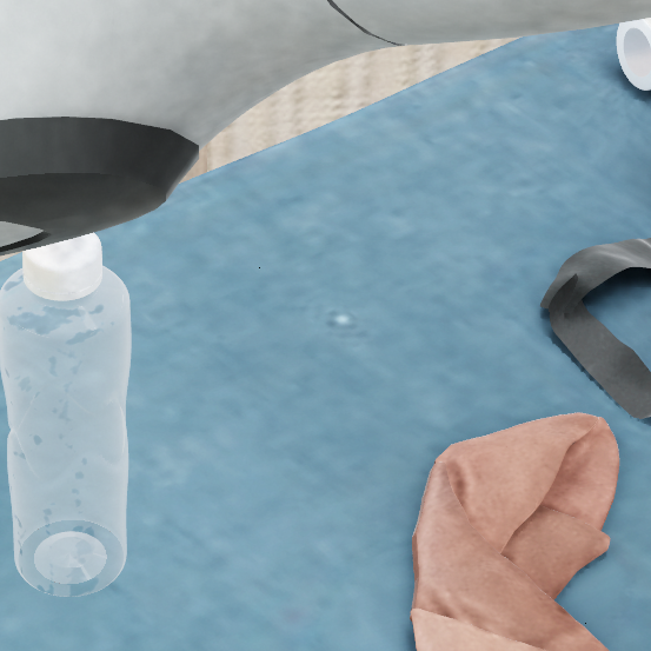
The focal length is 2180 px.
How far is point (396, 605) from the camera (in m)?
0.98
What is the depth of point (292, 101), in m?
1.86
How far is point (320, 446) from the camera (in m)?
1.06
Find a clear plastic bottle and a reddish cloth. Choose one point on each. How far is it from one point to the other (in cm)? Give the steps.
Clear plastic bottle: pixel (60, 431), depth: about 91.3 cm
Reddish cloth: pixel (478, 592), depth: about 97.4 cm
Offset in the image plane: about 19.6 cm
Depth offset = 97.4 - 91.3 = 6.1 cm
Total distance = sqrt(offset in the image plane^2 + depth offset^2) = sqrt(19.6^2 + 6.1^2) = 20.5 cm
